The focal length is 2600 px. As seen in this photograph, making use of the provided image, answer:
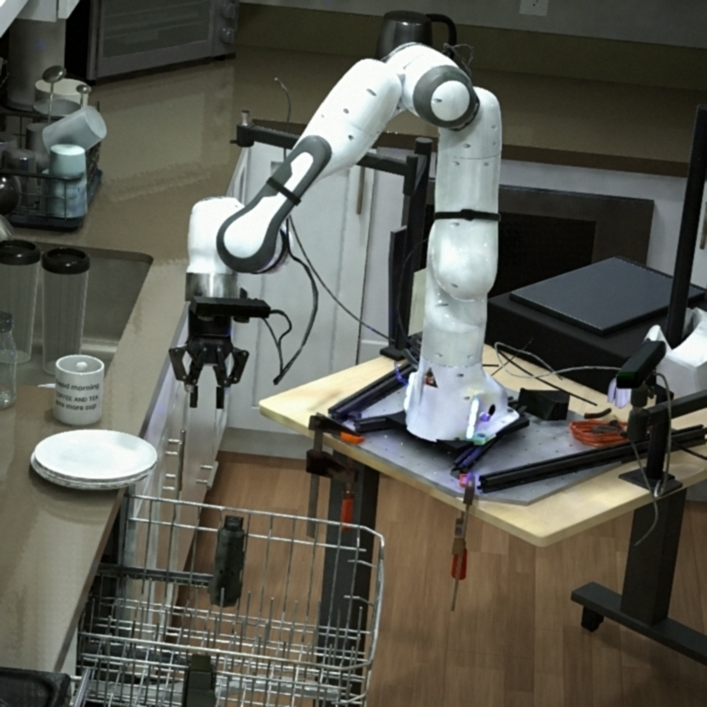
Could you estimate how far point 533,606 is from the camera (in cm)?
592.1

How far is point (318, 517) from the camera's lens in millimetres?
6250

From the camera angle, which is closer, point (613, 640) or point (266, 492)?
point (613, 640)

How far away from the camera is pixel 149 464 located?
4.22 meters

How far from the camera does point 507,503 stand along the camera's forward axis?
14.756 feet

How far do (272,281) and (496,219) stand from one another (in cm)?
185.7

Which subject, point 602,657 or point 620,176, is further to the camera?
point 620,176

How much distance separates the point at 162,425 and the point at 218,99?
4.962ft

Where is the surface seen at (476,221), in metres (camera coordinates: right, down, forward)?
(0.211, -0.226, 4.454)

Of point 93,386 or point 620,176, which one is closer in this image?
point 93,386

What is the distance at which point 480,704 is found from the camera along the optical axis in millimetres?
5490

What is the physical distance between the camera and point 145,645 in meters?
5.08

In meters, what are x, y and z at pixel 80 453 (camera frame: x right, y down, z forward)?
(-0.447, 0.164, 4.260)

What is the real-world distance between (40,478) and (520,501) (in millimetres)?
843

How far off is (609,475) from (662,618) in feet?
3.71

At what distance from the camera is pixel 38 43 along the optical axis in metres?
5.95

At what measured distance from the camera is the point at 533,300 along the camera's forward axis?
200.88 inches
